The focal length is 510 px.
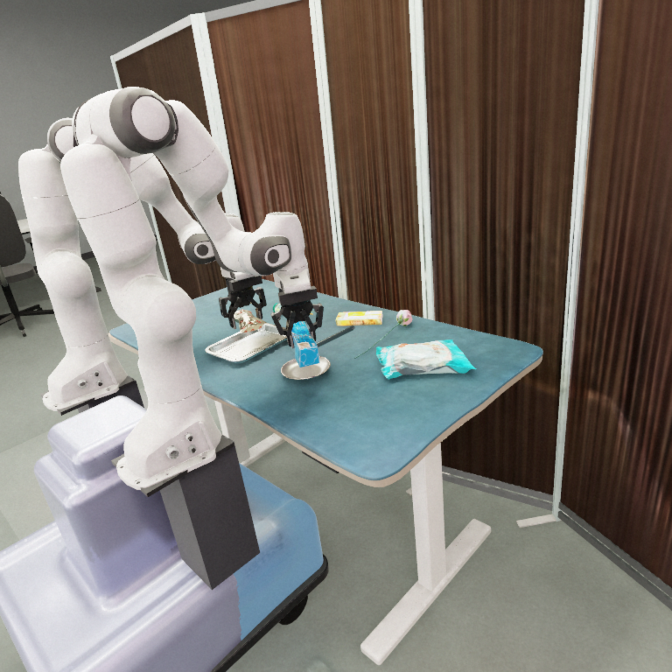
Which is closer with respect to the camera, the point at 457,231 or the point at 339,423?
the point at 339,423

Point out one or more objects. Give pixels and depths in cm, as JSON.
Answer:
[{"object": "yellow packet", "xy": [343, 321], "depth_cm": 165.5}]

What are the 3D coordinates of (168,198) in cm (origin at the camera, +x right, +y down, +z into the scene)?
(-46.8, -38.5, 143.1)

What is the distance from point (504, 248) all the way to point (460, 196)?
0.657ft

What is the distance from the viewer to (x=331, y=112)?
1.836 m

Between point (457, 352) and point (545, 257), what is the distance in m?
0.404

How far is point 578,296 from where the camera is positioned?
142.6 cm

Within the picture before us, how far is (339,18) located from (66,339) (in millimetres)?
1302

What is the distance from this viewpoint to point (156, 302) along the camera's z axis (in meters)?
0.895

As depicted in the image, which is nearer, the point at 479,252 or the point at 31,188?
the point at 31,188

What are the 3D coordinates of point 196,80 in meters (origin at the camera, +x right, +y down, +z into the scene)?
(-0.549, -1.006, 2.016)

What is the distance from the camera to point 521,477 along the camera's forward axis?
1.795 metres

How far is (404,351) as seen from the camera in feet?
4.370

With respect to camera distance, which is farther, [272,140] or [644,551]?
[272,140]

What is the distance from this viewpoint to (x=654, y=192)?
116.5 centimetres

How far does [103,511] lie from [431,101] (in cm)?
135.6

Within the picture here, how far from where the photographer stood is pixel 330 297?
1934 mm

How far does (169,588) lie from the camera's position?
1224 millimetres
